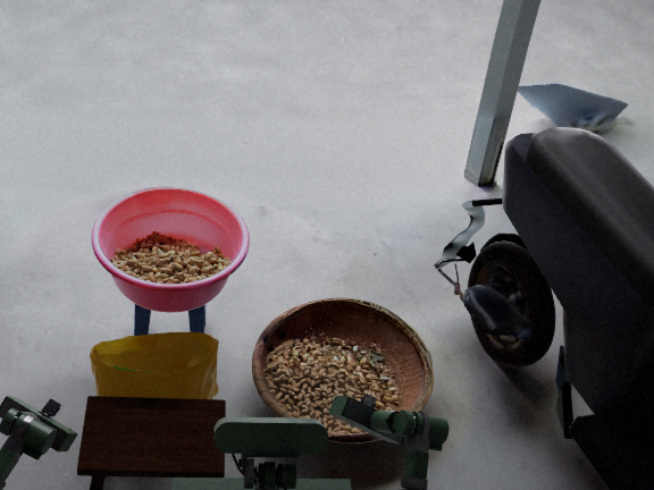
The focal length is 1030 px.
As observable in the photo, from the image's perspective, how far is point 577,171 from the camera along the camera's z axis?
257.5cm

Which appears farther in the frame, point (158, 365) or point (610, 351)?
point (158, 365)

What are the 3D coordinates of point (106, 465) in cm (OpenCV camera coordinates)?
(-51.1, 51.1, 236.6)

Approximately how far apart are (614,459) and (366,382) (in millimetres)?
731

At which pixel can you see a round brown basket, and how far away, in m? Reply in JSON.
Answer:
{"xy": [369, 327], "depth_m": 3.013}

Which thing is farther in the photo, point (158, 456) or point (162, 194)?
point (162, 194)

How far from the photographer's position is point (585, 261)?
8.221 feet

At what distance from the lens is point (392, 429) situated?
204.7 cm

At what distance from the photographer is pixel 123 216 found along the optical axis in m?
2.75

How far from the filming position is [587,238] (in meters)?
2.51

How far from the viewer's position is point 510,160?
2754 millimetres

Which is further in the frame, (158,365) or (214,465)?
(158,365)

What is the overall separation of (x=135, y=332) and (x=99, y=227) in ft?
1.06

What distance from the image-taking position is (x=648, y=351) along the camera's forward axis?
2.39 metres

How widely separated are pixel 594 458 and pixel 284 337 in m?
0.93

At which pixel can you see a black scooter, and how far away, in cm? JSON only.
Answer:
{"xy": [577, 245], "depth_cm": 252.9}

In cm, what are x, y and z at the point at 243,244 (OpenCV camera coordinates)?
(-21.7, -0.1, 265.8)

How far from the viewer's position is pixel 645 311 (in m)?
2.35

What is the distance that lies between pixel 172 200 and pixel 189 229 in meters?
0.10

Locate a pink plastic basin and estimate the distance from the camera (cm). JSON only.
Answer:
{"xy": [153, 205], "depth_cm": 280.2}
